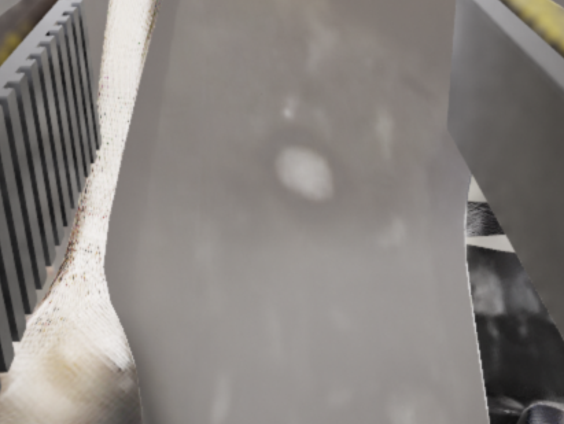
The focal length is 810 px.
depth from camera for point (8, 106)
71mm
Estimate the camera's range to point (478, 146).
97mm
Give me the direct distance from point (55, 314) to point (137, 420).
24mm
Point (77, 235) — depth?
145mm
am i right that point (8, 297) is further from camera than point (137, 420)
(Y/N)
N
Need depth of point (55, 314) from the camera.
141mm
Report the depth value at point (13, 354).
71mm
